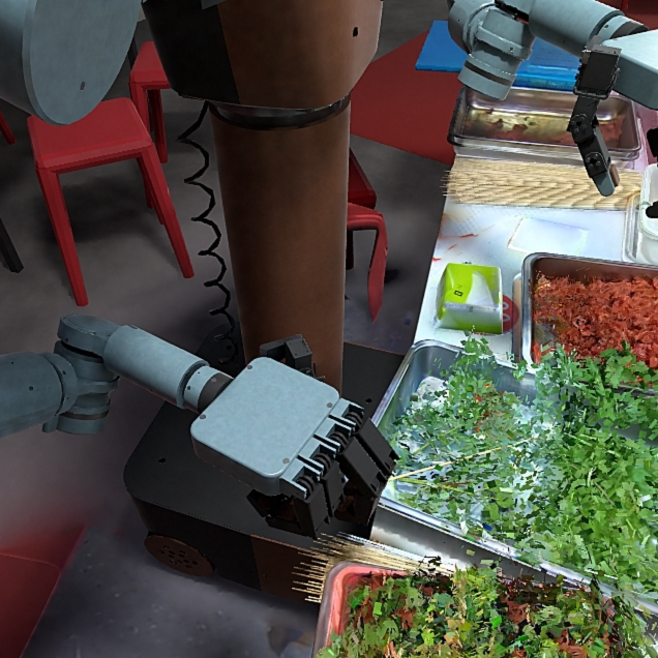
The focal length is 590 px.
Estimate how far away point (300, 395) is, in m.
0.51
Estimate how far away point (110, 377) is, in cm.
57.7
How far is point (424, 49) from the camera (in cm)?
138.3
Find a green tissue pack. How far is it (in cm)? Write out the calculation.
Pixel: (484, 300)
Endpoints: (436, 294), (502, 301)
Size in the image = √((502 − 436)² + (301 − 294)²) = 66 px
True size ≈ 9.7 cm
Distance = focal length × true size ÷ size in the image = 590 × 9.7 ÷ 66 = 86.7 cm
